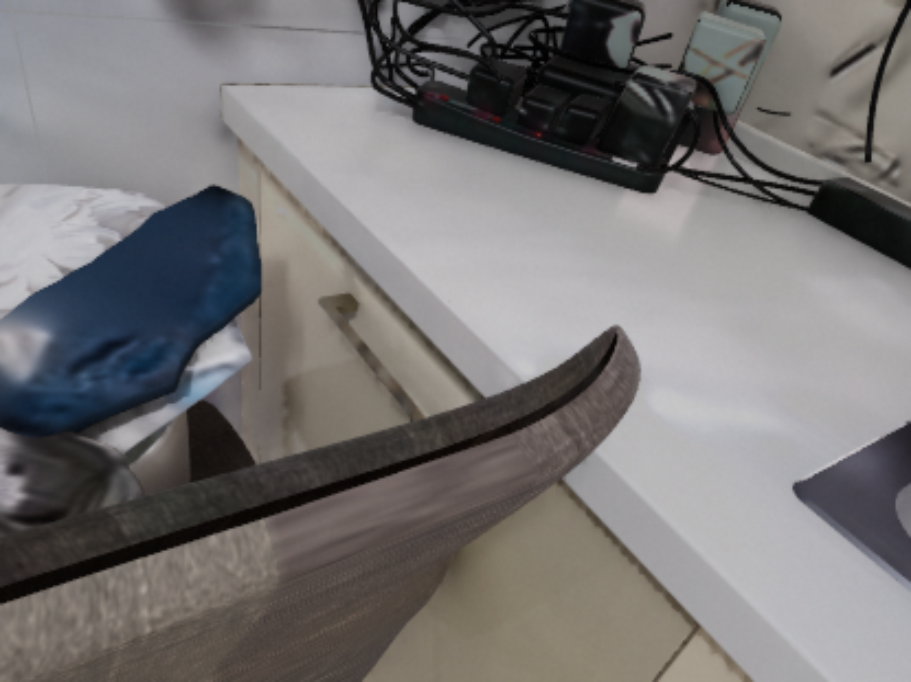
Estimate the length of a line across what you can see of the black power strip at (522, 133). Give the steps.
Actual size ~ 26.3 cm
Opposite edges: (417, 98), (662, 180)
Size in the image = sqrt((662 - 417)**2 + (180 - 98)**2) = 258 px
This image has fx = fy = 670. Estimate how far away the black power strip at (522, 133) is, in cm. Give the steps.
Distance = focal length * actual size / size in the image = 670 * 26.3 / 258 = 68.3 cm
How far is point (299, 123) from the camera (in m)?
0.645
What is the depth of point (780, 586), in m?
0.317
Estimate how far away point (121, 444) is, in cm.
46.0
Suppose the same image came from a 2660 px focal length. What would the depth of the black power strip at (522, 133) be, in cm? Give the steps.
Distance = focal length * actual size / size in the image = 2660 * 26.3 / 258 = 271.2 cm
